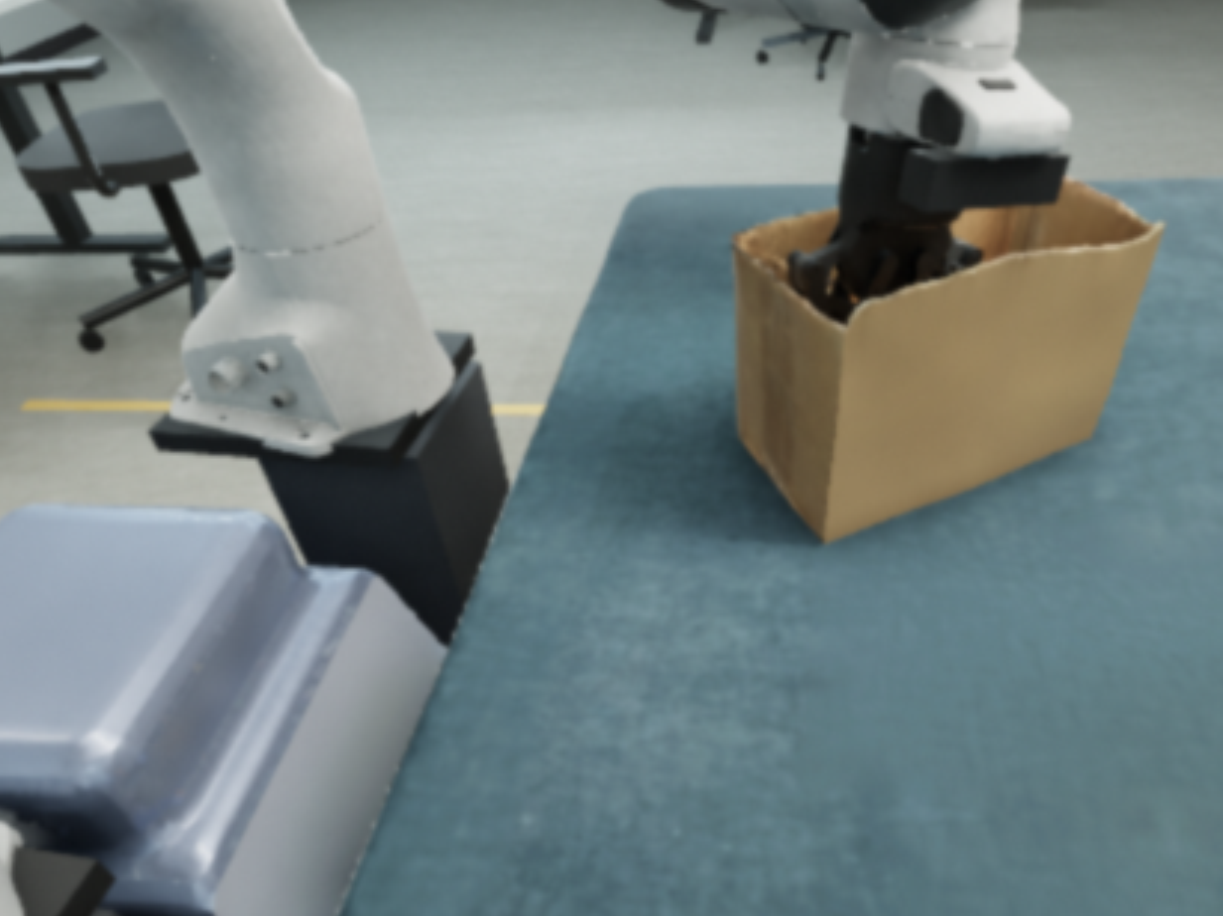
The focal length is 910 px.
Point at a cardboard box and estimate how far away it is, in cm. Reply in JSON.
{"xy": [1034, 298], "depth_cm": 53.8}
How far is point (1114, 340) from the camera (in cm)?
59.4
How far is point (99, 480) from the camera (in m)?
1.968
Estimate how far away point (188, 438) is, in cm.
70.2
